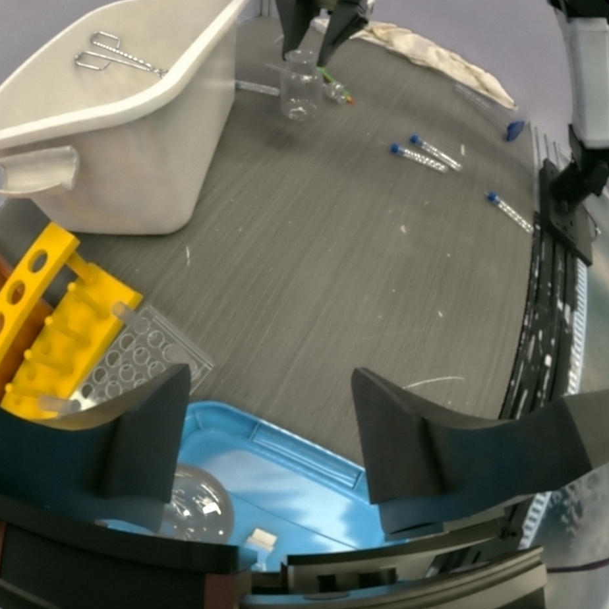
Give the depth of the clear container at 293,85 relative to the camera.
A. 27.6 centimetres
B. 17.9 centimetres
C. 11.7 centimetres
A
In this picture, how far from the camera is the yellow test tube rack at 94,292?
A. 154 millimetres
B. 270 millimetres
B
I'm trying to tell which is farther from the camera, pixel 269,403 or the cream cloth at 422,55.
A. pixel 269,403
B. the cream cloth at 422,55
B
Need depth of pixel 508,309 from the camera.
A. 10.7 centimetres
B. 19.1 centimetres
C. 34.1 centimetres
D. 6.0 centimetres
C
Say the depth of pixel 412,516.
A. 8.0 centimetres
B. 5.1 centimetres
A
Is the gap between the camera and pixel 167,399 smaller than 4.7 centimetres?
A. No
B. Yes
A
